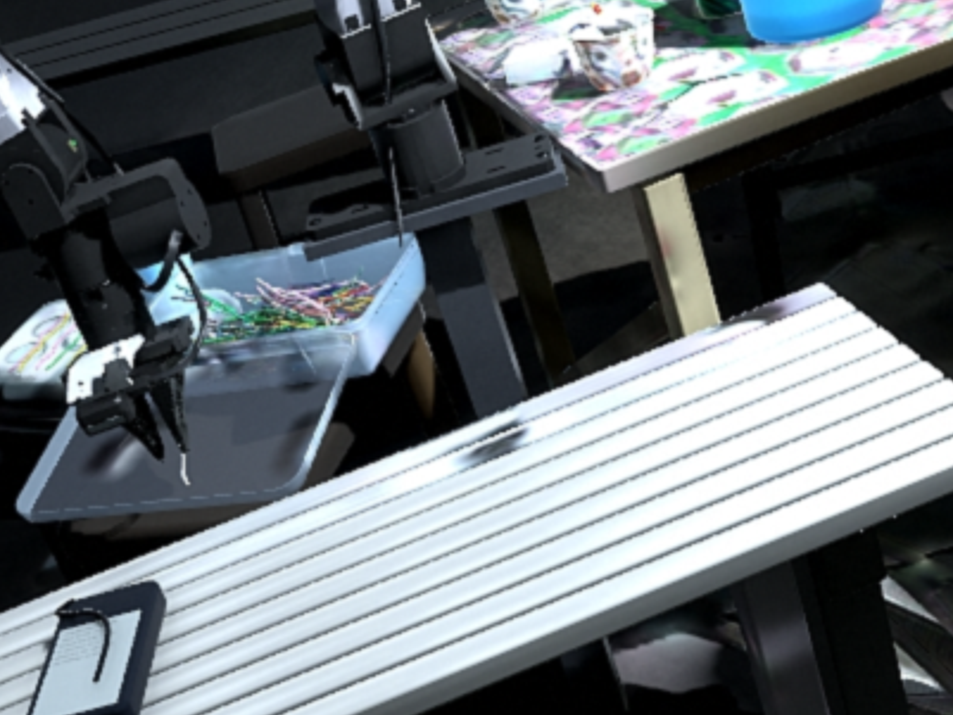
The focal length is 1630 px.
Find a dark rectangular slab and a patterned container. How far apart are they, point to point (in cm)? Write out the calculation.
Dark rectangular slab: pixel (79, 701), depth: about 103.2 cm
Patterned container: pixel (626, 32), depth: about 129.2 cm
Difference across the image: about 61.6 cm
Depth difference = 129.2 - 103.2 = 26.0 cm
Distance = sqrt(difference across the image^2 + depth difference^2) = sqrt(61.6^2 + 26.0^2) = 66.9 cm
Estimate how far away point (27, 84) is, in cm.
123.1
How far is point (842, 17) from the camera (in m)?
1.287
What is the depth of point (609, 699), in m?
1.495
